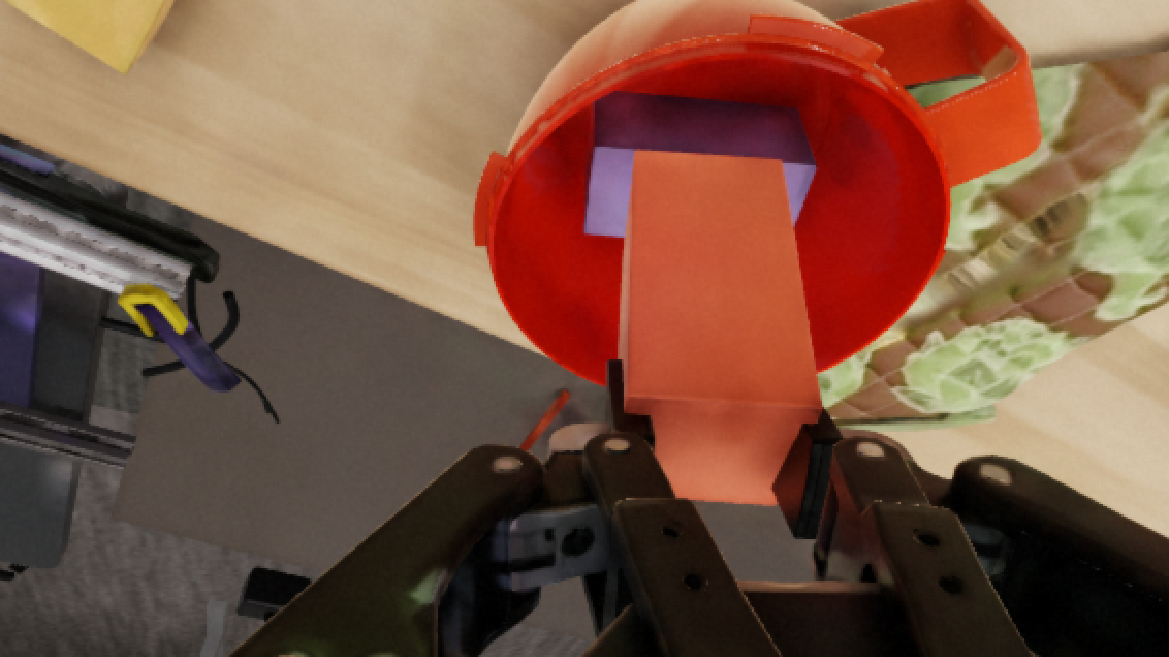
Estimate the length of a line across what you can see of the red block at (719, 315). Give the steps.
Real span ≈ 8.3 cm
Opposite edges: (719, 155), (719, 502)
Span in the image = 502 - 155 = 347 px
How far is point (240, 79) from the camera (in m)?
0.274
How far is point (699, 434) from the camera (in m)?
0.145
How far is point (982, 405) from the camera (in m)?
0.390
